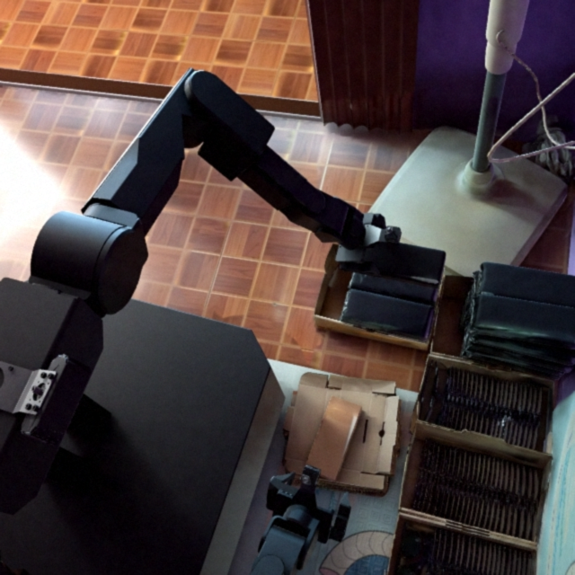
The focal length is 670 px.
The flattened cardboard box at [355, 460] has a depth from the camera of 4.5 feet.
The Euclidean distance from the flattened cardboard box at [355, 460] to pixel [439, 192] measures 2.1 feet.
Between pixel [42, 519] and pixel [379, 400], the distance is 2.3 feet.
Measured from the camera, pixel [445, 562] is 4.3 feet away.
